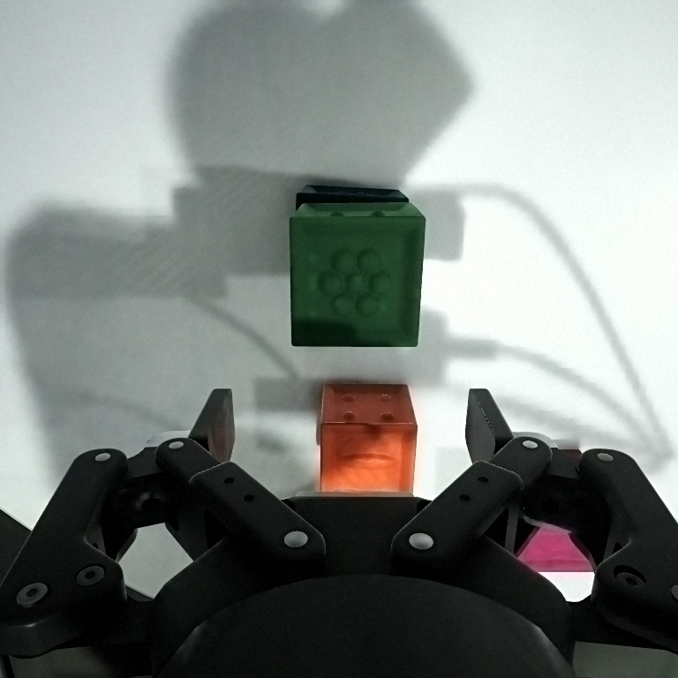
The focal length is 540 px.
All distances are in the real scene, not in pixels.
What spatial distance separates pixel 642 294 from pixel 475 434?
20.8 centimetres

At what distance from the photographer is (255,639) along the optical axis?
0.071 meters

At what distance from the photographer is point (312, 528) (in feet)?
0.374

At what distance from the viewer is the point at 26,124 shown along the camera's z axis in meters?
0.304

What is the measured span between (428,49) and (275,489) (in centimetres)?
28.9

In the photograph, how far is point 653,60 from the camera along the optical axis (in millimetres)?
286

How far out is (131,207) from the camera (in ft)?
1.042

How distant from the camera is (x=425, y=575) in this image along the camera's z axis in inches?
4.18

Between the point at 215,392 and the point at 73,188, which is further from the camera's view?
the point at 73,188

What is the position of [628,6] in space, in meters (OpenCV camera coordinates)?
(0.148, -0.170, 0.278)

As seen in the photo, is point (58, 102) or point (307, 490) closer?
point (58, 102)

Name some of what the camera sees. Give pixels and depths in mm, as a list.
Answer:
- green cube (348, 252): 217 mm
- blue cube (303, 196): 260 mm

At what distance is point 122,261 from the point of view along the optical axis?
32.9 centimetres

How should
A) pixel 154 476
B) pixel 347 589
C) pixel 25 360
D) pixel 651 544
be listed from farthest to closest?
pixel 25 360 → pixel 154 476 → pixel 651 544 → pixel 347 589

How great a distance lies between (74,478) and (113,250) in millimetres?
220

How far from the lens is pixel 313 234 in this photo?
215 mm

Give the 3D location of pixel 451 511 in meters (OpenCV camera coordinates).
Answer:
(0.025, 0.038, 0.119)

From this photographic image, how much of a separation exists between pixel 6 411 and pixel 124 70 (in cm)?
23.3
